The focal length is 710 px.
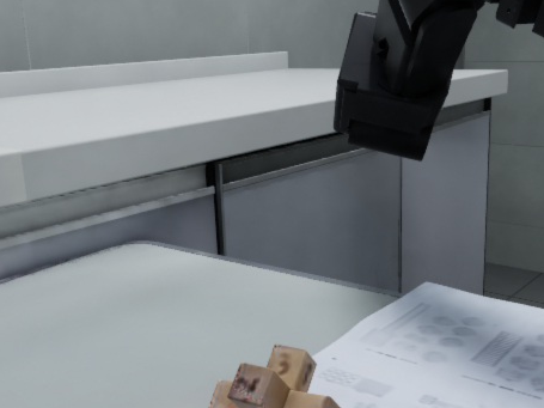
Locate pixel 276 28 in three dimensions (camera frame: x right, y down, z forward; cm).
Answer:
(1.2, -45.1, 183.8)

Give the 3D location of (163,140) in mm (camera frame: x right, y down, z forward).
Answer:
(-120, -70, 788)

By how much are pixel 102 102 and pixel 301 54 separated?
36.14 inches

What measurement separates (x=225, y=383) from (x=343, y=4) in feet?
5.945

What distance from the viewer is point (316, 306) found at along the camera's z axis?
0.589m

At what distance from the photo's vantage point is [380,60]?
0.673m

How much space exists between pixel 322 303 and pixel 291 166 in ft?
1.349

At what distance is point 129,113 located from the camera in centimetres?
94.5

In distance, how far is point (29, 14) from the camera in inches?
51.62

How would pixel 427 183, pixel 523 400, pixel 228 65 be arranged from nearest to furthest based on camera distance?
1. pixel 523 400
2. pixel 427 183
3. pixel 228 65

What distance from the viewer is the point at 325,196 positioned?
1.056 metres

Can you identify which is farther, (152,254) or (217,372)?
(152,254)

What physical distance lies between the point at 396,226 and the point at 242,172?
1.310ft

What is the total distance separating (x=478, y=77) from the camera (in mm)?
1391

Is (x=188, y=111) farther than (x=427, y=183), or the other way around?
(x=427, y=183)

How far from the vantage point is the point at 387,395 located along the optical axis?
1.442 feet

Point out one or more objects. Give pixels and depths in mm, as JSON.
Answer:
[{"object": "wooden burr puzzle", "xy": [270, 389], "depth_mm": 342}]

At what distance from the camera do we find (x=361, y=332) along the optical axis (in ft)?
1.734
